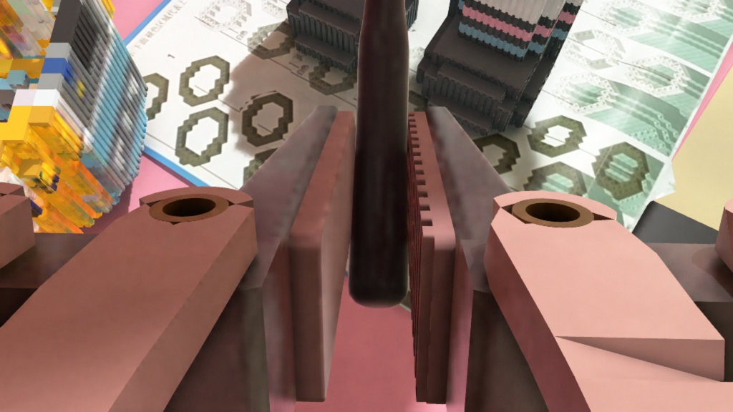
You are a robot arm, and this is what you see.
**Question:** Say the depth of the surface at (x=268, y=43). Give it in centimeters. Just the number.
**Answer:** 31.0

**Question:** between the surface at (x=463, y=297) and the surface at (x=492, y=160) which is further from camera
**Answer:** surface at (x=492, y=160)

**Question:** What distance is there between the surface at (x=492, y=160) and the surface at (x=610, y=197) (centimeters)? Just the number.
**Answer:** 5.5

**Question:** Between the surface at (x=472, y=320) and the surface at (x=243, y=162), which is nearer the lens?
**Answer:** surface at (x=472, y=320)

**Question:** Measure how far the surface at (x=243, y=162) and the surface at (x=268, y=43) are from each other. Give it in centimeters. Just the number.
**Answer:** 7.2

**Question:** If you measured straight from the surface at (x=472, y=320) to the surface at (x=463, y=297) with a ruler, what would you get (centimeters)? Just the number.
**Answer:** 0.5

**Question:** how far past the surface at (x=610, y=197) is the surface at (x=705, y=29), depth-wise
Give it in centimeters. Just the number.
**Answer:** 4.7

